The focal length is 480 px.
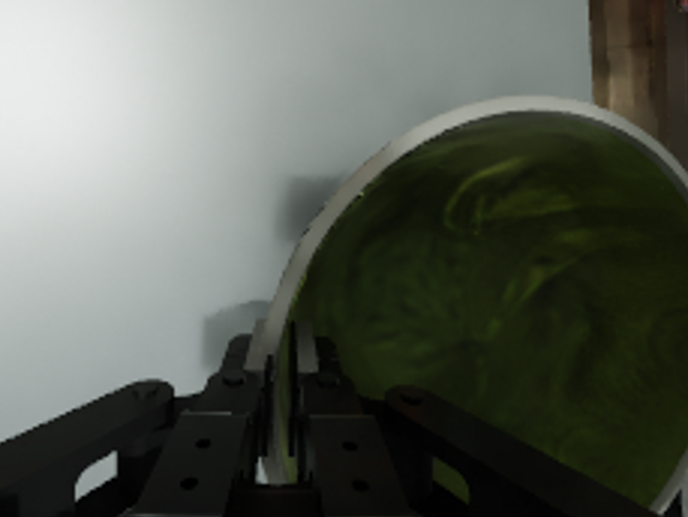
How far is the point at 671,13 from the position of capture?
1.071 metres

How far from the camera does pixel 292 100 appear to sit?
0.207m

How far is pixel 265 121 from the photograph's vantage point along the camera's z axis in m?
0.205

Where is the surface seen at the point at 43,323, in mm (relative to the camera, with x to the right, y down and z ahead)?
(-127, 24, 198)

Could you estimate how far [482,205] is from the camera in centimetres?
20.2

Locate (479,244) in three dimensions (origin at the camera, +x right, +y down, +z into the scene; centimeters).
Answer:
(5.5, -0.9, 20.8)

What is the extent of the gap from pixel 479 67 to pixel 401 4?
0.166ft

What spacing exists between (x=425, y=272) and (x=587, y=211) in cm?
6.8

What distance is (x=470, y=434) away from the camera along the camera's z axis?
0.100 m

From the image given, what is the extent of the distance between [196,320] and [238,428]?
141 millimetres

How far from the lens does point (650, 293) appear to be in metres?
0.197

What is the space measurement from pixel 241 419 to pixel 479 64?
0.208m

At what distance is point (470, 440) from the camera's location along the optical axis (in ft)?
0.323

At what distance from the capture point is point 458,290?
0.210m

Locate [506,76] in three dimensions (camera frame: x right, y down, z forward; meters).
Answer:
(0.081, -0.095, 0.237)

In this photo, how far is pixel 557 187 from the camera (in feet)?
0.637

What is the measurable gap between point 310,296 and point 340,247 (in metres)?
0.021
